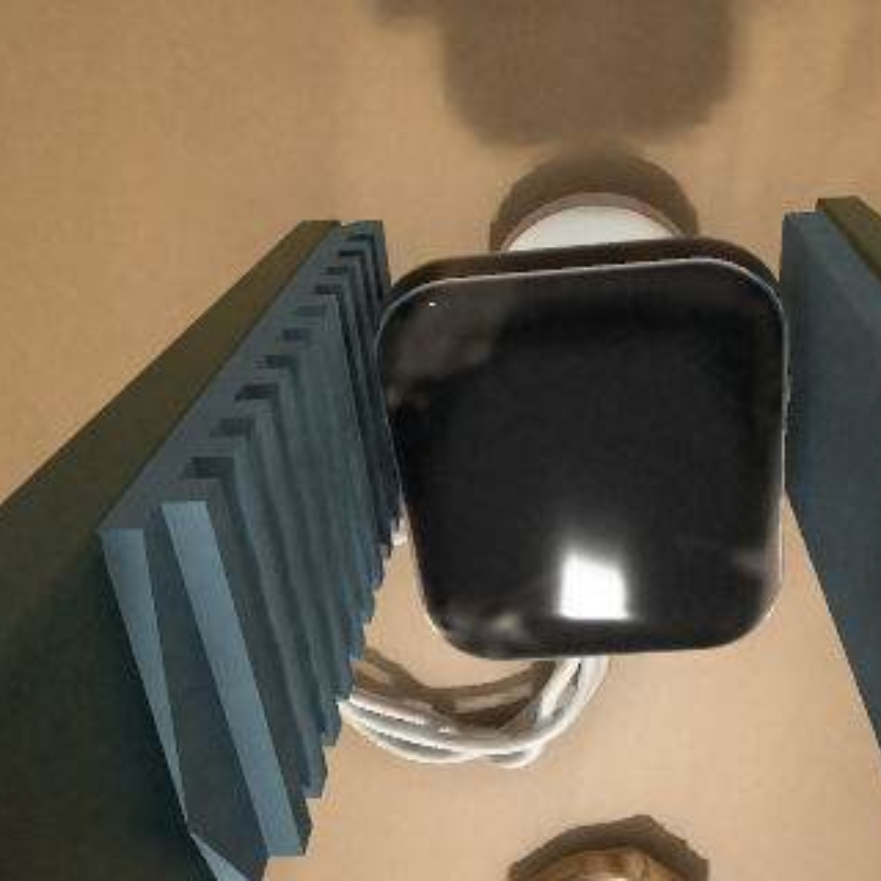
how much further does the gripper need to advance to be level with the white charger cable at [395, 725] 4 cm
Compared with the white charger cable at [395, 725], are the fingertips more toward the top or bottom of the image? Top
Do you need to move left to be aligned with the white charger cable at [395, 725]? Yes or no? Yes
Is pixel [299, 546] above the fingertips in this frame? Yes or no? No
